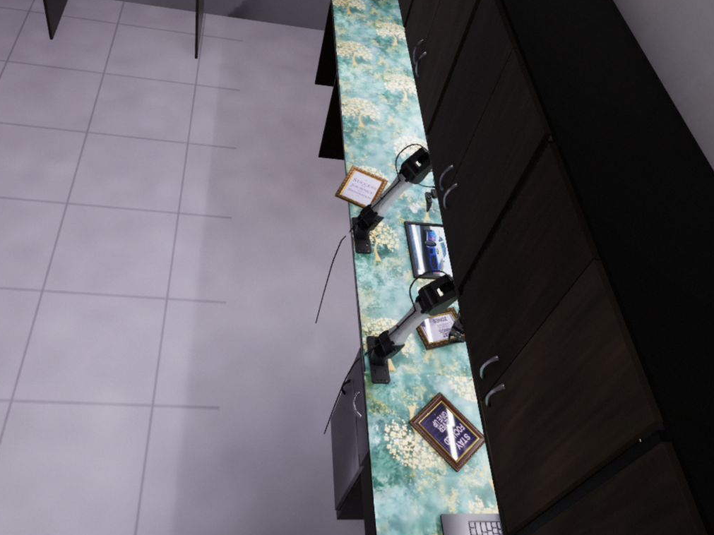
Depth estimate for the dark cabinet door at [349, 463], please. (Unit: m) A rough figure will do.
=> 2.5
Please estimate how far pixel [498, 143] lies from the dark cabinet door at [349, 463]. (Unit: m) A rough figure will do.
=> 1.4
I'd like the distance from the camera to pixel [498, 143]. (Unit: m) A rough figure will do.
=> 1.8
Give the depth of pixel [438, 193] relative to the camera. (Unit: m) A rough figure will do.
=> 2.2
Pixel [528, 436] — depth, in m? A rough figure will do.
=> 1.5
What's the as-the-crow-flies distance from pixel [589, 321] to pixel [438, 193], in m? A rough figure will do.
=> 1.0
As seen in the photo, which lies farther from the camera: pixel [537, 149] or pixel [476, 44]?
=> pixel [476, 44]
